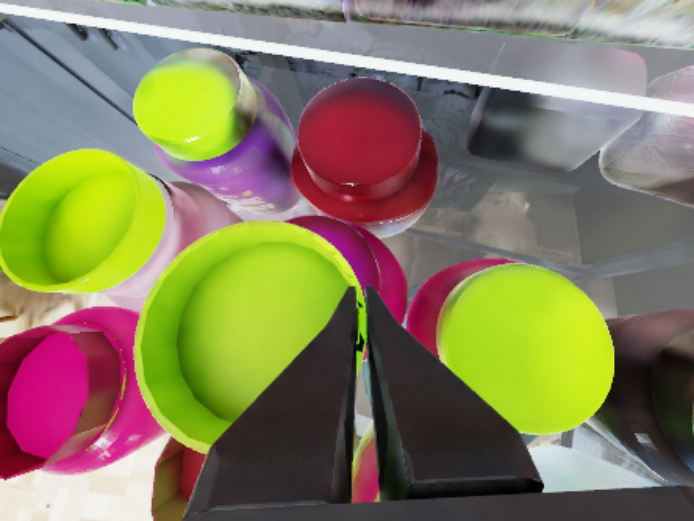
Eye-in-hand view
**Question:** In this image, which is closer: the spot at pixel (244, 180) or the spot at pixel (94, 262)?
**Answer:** the spot at pixel (94, 262)

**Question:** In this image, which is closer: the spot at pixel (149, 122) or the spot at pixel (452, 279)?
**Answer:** the spot at pixel (452, 279)

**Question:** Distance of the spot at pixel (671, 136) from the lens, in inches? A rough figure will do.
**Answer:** 8 in

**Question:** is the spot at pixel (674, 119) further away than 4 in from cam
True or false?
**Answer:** true

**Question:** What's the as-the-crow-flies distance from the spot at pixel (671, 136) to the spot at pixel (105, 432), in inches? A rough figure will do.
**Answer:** 19 in

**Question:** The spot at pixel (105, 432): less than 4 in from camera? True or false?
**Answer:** false

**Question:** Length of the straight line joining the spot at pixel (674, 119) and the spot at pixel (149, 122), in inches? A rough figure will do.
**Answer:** 16 in

